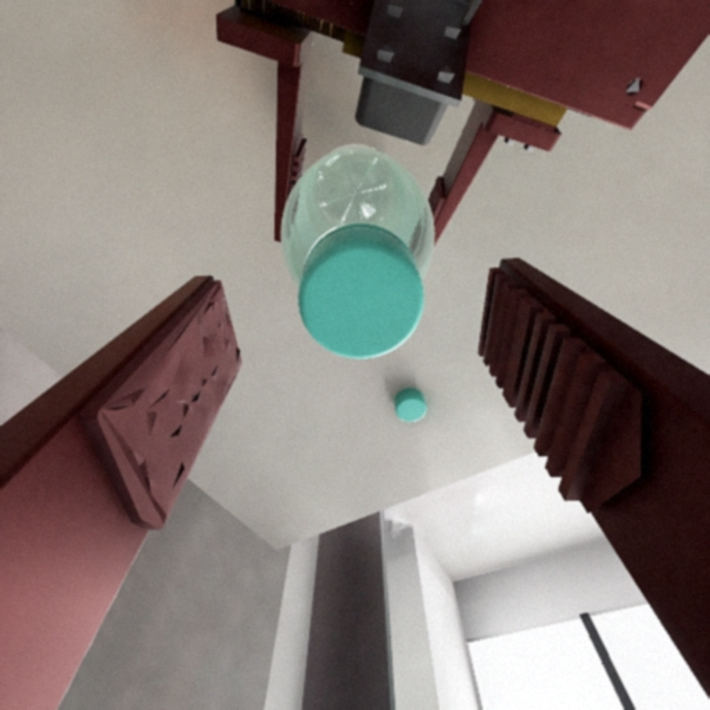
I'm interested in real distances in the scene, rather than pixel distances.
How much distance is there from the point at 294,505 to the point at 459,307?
1.088 ft

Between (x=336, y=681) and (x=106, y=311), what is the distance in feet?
1.904

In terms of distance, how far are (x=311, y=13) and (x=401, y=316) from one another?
9.5 centimetres

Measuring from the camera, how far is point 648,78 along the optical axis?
4.37 inches

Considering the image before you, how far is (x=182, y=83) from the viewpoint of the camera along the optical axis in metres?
0.243

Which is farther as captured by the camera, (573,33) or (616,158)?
(616,158)

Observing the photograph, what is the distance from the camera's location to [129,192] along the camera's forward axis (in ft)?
0.909

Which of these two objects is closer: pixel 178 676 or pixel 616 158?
pixel 616 158

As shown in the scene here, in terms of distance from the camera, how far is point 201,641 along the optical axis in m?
0.554

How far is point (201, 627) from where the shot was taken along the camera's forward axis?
0.574 metres

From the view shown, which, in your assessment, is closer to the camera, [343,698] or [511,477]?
[343,698]

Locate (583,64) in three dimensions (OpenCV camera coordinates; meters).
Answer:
(0.070, -0.089, 0.110)

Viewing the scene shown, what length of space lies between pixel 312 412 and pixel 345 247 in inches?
12.76

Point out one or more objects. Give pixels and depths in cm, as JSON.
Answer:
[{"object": "clear bottle", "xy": [393, 196], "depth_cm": 11.4}]

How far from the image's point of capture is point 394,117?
0.331 feet

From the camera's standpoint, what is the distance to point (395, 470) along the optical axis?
44.0cm

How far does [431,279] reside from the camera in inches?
12.39

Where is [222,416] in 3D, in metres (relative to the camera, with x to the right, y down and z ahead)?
(-0.145, 0.068, 0.394)
